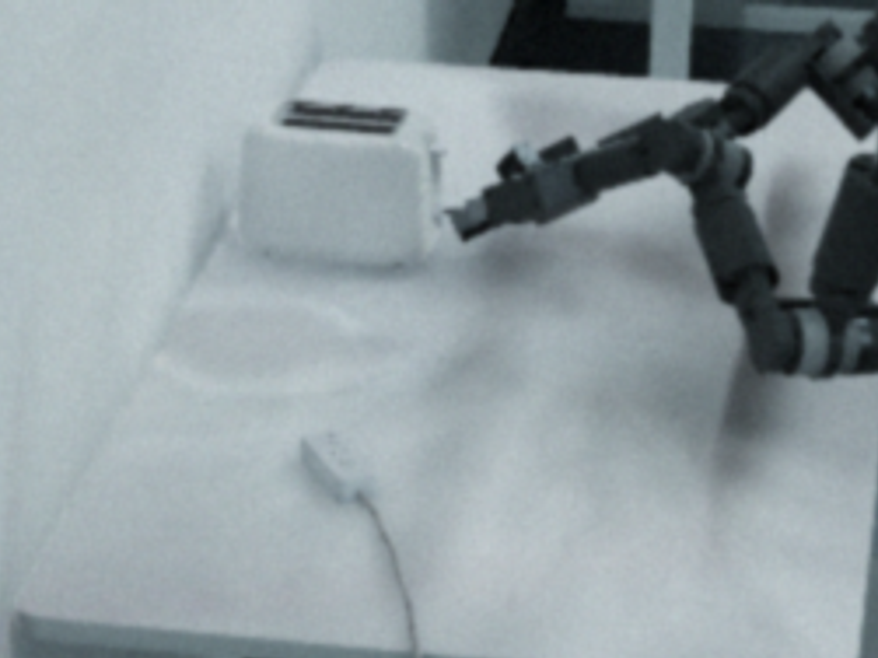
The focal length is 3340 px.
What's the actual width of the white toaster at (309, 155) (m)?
around 0.24 m
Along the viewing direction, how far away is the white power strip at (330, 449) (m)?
around 3.47 m
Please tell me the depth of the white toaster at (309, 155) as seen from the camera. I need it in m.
around 3.91 m
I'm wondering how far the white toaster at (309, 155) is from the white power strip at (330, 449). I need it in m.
around 0.57 m
